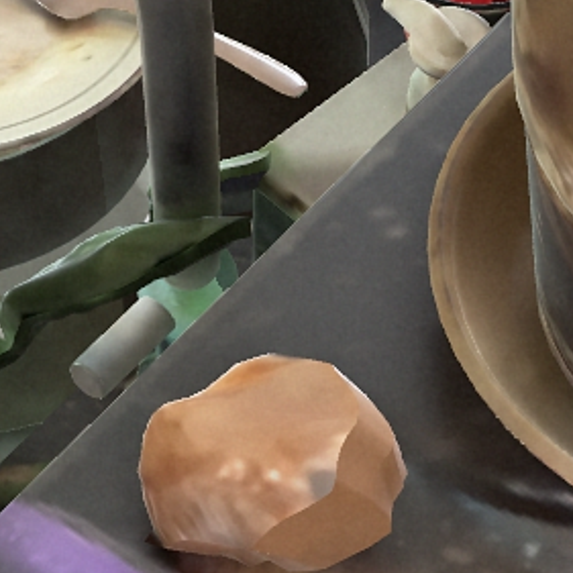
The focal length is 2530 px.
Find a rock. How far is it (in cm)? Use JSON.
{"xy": [233, 449], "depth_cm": 72.8}
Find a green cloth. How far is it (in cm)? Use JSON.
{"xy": [17, 323], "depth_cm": 93.3}
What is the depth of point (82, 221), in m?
1.14
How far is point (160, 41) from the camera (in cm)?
85.8
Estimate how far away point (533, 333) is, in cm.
80.8
